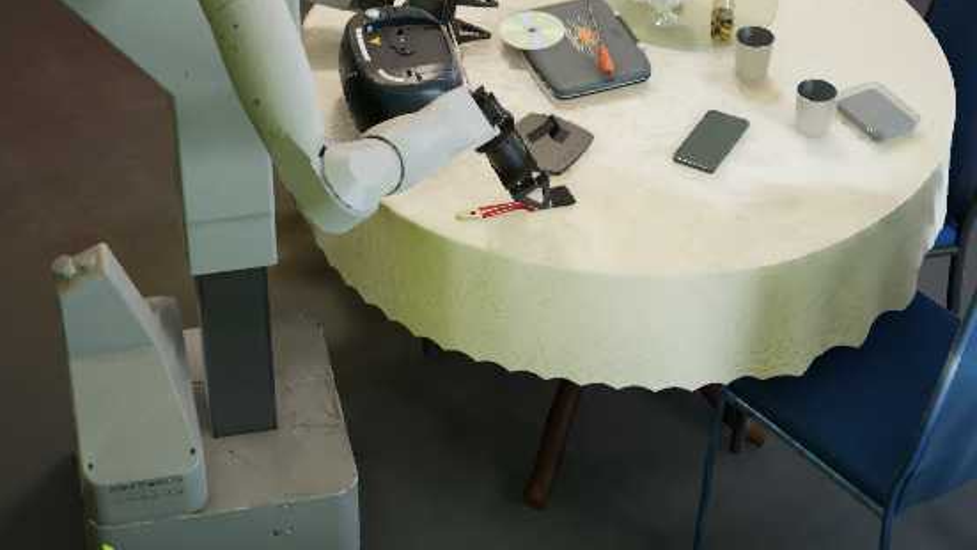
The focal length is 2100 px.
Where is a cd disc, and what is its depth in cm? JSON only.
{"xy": [545, 23], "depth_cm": 384.6}
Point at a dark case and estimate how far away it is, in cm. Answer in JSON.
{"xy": [570, 71], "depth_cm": 373.2}
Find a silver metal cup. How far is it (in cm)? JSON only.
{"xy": [747, 47], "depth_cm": 370.3}
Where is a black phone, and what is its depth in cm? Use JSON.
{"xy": [720, 142], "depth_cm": 360.4}
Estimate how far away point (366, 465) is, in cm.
418.1
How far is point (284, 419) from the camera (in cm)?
394.6
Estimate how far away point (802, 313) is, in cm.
346.5
